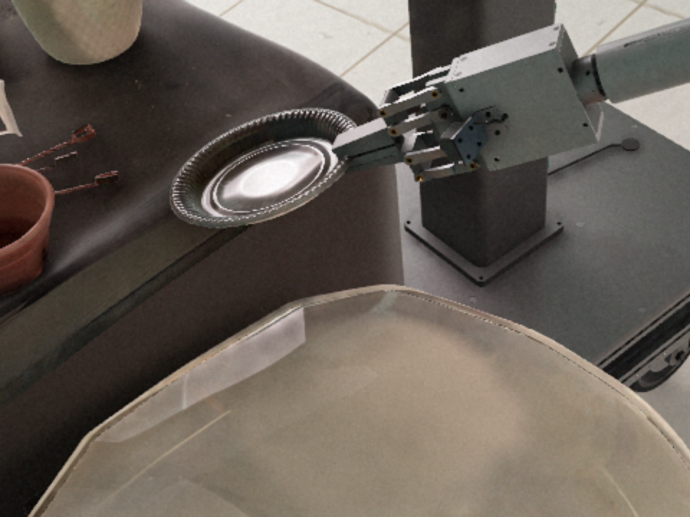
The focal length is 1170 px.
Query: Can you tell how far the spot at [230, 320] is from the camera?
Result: Estimated at 1150 millimetres.
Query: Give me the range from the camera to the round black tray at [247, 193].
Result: About 1045 millimetres.
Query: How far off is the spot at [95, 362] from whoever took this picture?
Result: 1037 millimetres, roughly.
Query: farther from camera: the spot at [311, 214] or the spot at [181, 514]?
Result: Looks like the spot at [311, 214].
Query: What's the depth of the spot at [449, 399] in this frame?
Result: The depth is 1012 millimetres.
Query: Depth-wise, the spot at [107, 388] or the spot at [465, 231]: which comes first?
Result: The spot at [107, 388] sits closer.
